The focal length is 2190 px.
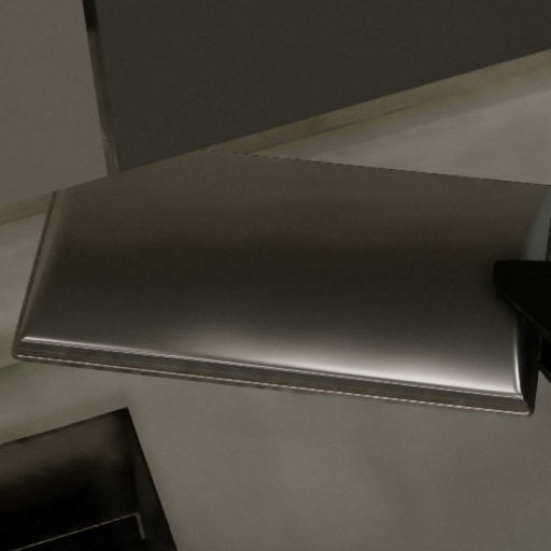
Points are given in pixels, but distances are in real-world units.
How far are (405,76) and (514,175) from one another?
0.736m

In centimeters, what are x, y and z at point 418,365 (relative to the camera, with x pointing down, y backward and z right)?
(4.0, -97.9, 6.4)

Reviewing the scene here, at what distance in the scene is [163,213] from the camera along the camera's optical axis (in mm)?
1020

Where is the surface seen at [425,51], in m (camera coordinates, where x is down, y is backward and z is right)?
(-0.059, -0.579, 0.040)

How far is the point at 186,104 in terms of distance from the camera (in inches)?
22.17

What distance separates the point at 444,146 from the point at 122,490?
28.4 centimetres

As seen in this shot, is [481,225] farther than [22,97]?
Yes

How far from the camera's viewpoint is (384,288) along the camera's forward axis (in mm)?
992

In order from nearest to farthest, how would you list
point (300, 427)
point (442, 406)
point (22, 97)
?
point (22, 97) → point (442, 406) → point (300, 427)

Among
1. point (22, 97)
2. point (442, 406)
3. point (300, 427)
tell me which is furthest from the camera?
point (300, 427)

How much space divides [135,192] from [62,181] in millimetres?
460

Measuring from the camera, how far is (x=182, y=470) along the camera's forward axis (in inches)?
48.57

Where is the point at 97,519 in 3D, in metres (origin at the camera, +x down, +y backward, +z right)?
(0.130, -1.164, -0.095)

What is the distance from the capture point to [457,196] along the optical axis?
1.025 meters

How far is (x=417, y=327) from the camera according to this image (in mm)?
984

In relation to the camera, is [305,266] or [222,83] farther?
[305,266]

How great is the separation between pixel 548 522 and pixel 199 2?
725mm

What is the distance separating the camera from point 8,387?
4.161 feet

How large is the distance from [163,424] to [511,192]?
0.310m

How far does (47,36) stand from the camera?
525 millimetres

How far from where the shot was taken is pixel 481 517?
1212mm

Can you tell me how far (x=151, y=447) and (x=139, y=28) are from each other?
727 mm
